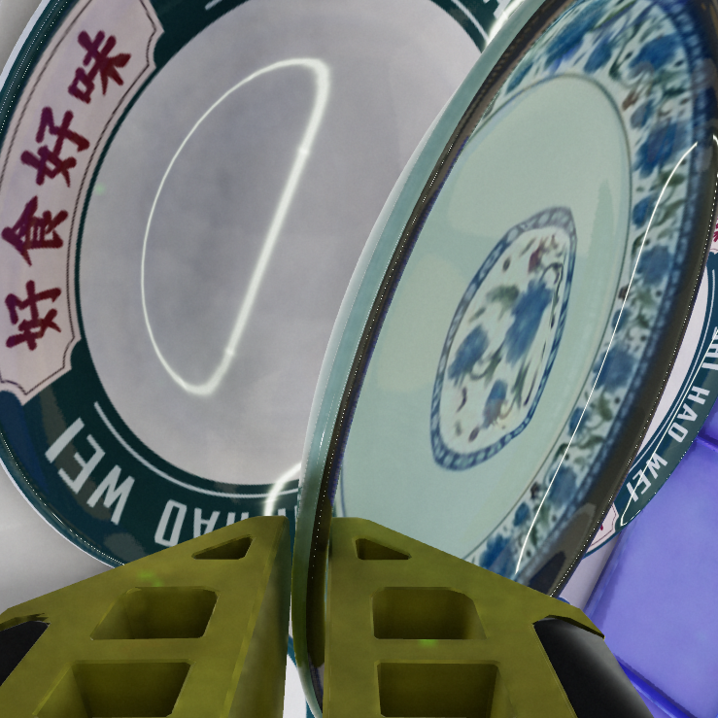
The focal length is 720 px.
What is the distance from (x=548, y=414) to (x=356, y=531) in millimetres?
103

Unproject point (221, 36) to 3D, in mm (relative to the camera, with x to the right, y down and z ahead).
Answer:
(-27, -64, 142)

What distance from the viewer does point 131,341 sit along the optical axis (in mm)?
158

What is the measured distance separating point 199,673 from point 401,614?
0.081 feet

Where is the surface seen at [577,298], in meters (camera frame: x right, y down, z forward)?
(0.051, -0.014, 0.168)

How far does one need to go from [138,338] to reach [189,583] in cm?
9.2

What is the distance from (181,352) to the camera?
0.17 m

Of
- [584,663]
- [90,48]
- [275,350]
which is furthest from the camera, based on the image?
[275,350]

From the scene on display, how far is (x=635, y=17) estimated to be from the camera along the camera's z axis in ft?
0.40

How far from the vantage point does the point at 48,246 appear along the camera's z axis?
13.3 centimetres

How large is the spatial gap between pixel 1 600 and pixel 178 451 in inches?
2.13

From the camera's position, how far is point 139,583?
0.08 metres

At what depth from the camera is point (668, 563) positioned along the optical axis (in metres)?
0.40

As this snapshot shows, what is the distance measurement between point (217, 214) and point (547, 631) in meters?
0.12

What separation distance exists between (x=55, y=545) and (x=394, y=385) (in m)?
0.11

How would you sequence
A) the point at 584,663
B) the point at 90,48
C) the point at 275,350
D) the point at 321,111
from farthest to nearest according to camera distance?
1. the point at 275,350
2. the point at 321,111
3. the point at 90,48
4. the point at 584,663

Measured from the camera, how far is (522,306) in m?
0.14

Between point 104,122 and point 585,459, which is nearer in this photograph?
point 104,122

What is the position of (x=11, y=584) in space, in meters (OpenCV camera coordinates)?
(-0.083, 0.054, 0.172)

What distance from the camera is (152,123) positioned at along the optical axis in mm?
141

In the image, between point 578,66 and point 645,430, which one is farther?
point 645,430

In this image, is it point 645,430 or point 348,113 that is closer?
point 348,113

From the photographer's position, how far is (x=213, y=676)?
61mm
